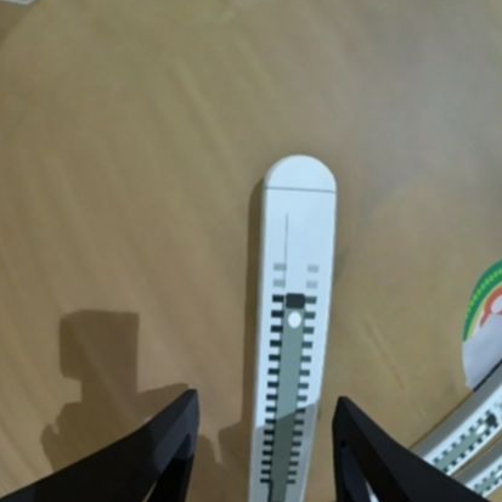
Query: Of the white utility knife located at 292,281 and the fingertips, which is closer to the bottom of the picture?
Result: The fingertips.
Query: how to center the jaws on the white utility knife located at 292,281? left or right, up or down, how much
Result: 6 millimeters right, 41 millimeters up.
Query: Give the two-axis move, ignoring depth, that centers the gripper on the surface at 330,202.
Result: 17 millimeters right, 64 millimeters up.
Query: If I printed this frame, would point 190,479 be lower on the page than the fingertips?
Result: Yes.
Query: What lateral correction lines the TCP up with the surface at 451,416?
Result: 78 millimeters right.
